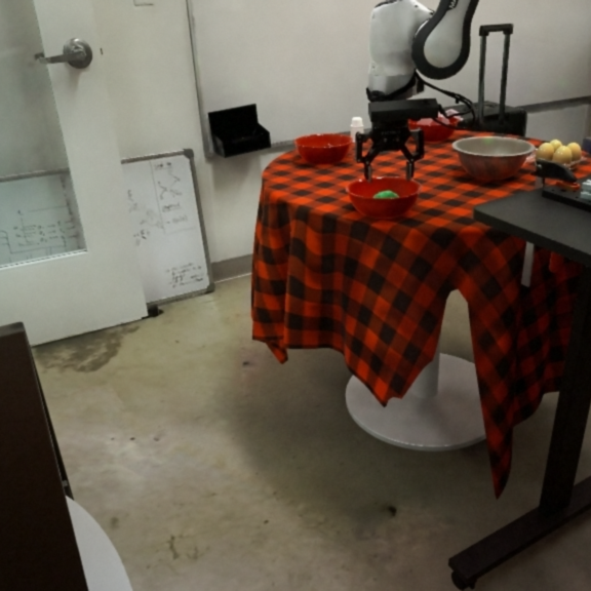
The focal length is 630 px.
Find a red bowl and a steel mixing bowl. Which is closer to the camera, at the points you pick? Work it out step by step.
Red bowl: pixel (385, 209), depth ≈ 127.4 cm
Steel mixing bowl: pixel (493, 165), depth ≈ 147.8 cm
Depths: 127.4 < 147.8
Closer to the camera: red bowl
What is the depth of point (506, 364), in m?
1.328
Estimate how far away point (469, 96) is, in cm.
306.2
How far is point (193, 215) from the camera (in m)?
2.554
